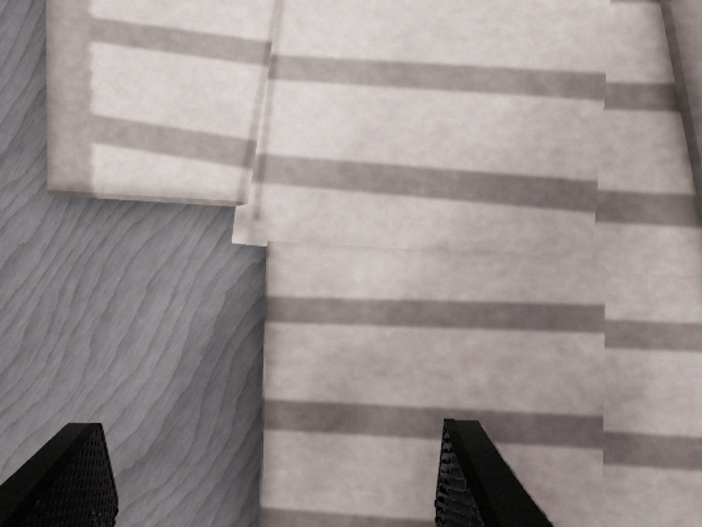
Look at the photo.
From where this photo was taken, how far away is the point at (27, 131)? 16.1 centimetres.
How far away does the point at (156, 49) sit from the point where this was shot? 15.2 centimetres.
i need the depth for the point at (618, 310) 13.6 centimetres.
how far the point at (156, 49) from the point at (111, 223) 4.7 centimetres.
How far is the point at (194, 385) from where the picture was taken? 15.2 centimetres.
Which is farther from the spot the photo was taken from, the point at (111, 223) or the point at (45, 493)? The point at (111, 223).
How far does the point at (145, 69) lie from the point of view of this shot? 15.2 centimetres.
